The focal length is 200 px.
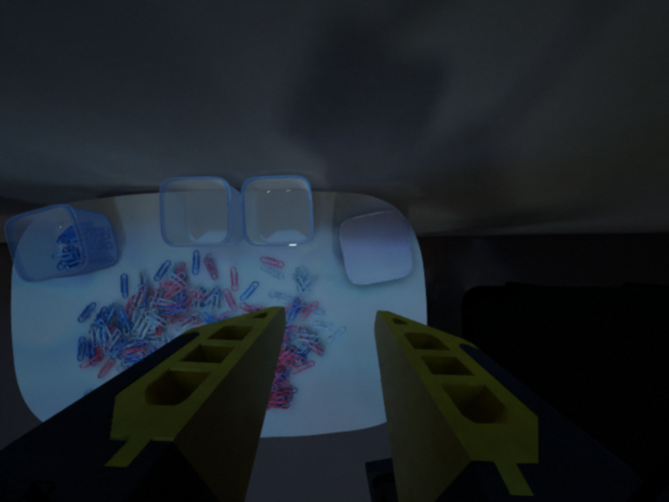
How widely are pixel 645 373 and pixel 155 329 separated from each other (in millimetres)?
927

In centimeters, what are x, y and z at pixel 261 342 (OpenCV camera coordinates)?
(-2.5, 3.2, 6.8)

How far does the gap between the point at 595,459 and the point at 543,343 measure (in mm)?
606

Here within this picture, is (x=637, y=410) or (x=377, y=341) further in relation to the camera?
(x=637, y=410)

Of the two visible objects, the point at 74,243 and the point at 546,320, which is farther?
the point at 546,320

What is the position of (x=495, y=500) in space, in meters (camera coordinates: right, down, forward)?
(0.023, 0.036, 0.028)

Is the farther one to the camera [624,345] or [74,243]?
[624,345]

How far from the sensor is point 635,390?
1.384ft

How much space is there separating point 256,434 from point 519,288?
0.580 metres

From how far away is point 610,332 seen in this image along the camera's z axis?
430 millimetres

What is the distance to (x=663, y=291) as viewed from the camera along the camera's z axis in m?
0.430

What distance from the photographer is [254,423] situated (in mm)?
67

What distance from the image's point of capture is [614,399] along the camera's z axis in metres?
0.422

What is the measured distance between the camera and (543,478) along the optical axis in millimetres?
30

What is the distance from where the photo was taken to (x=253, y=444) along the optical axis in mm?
67

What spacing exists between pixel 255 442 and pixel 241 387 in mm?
31

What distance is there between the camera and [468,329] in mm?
441

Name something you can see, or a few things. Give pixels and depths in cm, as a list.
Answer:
- clear container (36, 264): 22.3 cm
- white plastic lid (375, 244): 23.1 cm
